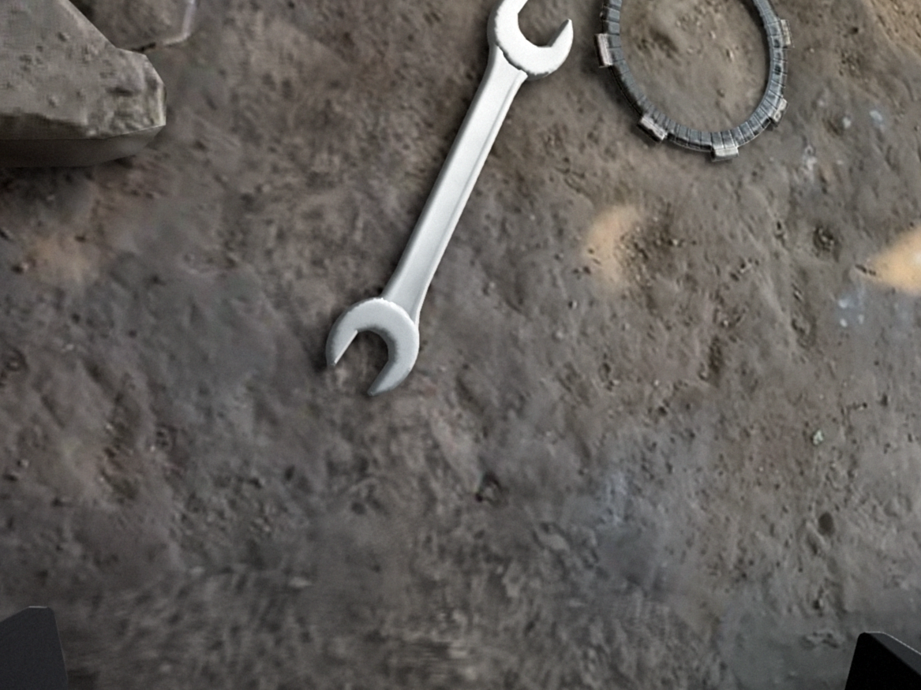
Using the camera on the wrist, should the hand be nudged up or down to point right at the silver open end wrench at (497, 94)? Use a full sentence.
To point right at the silver open end wrench at (497, 94), the image-frame shift for the gripper is up.
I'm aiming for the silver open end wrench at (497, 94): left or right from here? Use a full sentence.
From the hand's current position, the silver open end wrench at (497, 94) is to the right.
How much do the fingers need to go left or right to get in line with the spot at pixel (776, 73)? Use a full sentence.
Compared with the fingertips, the spot at pixel (776, 73) sits off to the side by 165 mm to the right.
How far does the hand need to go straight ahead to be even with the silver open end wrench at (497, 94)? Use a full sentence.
The silver open end wrench at (497, 94) lies ahead of the gripper tips, along the gripper axis, by 312 mm.
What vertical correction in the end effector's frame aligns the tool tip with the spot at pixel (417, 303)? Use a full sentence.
The TCP, moving up or down in the gripper frame to center on the spot at pixel (417, 303), needs to go 49 mm down.
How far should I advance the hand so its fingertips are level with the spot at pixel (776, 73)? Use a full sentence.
Along where the gripper points, the separation between its tips and the spot at pixel (776, 73) is 383 mm.
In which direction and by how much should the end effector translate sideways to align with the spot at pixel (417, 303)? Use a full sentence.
The TCP must translate sideways to align with the spot at pixel (417, 303), by 22 mm to the left.
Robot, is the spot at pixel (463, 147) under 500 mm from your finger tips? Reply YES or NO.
YES
